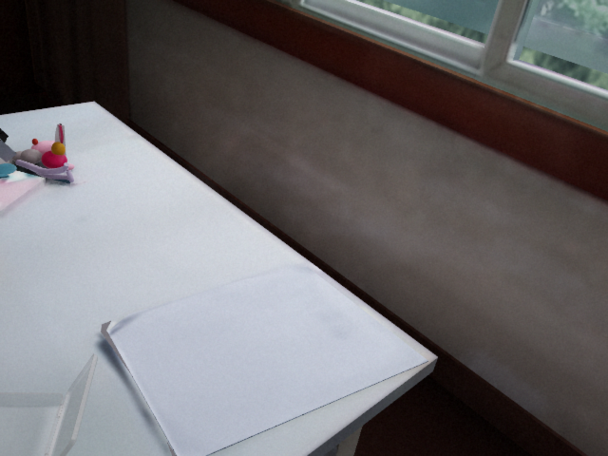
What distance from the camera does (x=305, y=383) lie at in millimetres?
623

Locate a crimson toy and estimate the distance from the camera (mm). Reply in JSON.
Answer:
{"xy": [56, 161], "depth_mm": 924}

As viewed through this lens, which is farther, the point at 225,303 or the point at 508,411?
the point at 508,411

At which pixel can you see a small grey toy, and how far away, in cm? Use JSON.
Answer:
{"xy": [32, 159], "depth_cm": 93.2}

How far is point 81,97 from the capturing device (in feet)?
8.75

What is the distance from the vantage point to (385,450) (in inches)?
56.74

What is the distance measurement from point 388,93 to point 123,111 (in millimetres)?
1595

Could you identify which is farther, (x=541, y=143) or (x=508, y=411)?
(x=508, y=411)

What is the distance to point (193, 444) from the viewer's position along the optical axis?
0.54 meters

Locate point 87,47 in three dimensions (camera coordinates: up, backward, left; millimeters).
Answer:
(807, -2529, 969)

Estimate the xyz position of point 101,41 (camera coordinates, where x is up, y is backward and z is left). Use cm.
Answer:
(82.5, -249.3, 89.7)

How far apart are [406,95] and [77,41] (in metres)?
1.75

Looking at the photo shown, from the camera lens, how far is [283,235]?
6.606 ft

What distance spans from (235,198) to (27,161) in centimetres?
126.7

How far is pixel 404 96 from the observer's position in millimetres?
1450

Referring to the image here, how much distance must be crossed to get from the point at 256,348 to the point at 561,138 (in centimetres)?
86.3

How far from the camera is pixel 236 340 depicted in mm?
664

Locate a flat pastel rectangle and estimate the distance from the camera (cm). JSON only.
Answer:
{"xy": [20, 180], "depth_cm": 88.6}

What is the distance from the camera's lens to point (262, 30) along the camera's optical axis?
1.77m

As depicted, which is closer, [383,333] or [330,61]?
[383,333]
